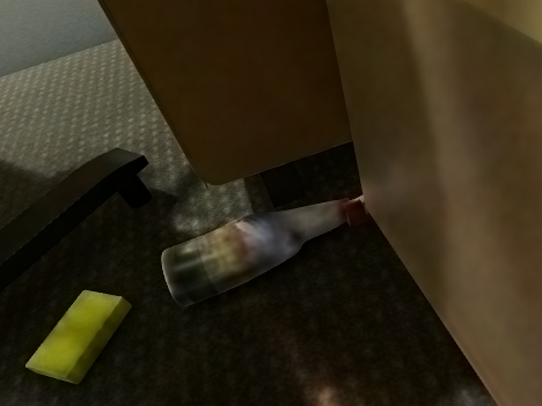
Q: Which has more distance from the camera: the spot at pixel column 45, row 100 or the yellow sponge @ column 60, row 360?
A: That would be the spot at pixel column 45, row 100.
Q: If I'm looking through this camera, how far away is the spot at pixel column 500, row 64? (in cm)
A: Approximately 14.5 cm.
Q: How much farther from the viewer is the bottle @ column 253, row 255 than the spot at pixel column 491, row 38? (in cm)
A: It's 36.2 cm farther away.
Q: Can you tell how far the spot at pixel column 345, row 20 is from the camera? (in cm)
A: 30.1 cm, roughly.
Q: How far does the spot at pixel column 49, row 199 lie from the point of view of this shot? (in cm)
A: Around 66.9 cm.
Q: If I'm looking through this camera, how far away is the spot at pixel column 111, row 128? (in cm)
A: Roughly 97.4 cm.
